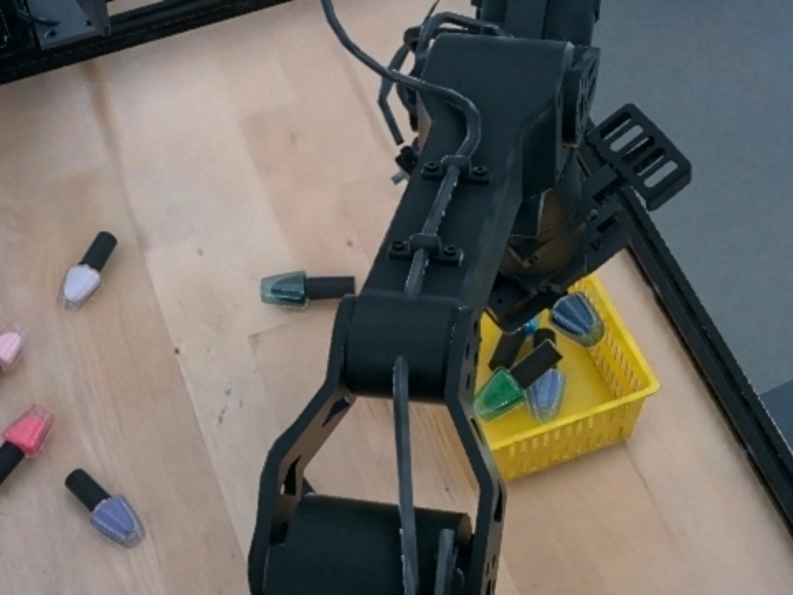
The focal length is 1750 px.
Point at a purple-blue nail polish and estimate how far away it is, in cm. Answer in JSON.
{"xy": [126, 526], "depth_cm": 102.3}
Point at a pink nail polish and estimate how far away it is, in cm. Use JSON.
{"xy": [33, 437], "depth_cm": 107.3}
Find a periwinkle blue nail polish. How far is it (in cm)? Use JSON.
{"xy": [539, 402], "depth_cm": 105.2}
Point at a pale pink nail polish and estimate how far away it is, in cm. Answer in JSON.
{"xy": [4, 349], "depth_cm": 111.8}
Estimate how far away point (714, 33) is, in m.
2.52
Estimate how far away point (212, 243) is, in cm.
118.6
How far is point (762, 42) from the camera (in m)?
2.50
